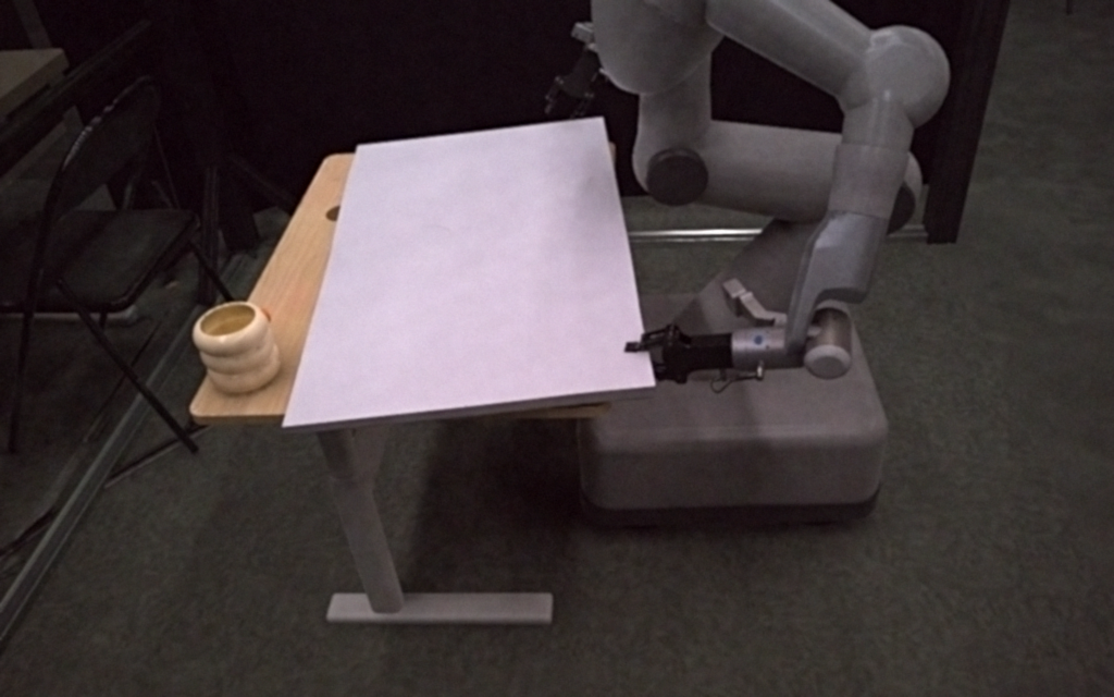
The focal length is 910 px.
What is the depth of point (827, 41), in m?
1.091
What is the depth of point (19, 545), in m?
1.923
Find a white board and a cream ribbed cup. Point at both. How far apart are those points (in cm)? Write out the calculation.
White board: at (524, 313), depth ≈ 134.9 cm
Cream ribbed cup: at (237, 354), depth ≈ 126.4 cm
Difference across the image ≈ 40.0 cm
Depth difference = 134.9 − 126.4 = 8.5 cm
Distance = √(difference across the image² + depth difference²) = √(40.0² + 8.5²) = 40.9 cm
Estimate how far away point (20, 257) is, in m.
2.043
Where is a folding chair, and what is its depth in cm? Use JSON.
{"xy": [94, 244], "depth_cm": 206.5}
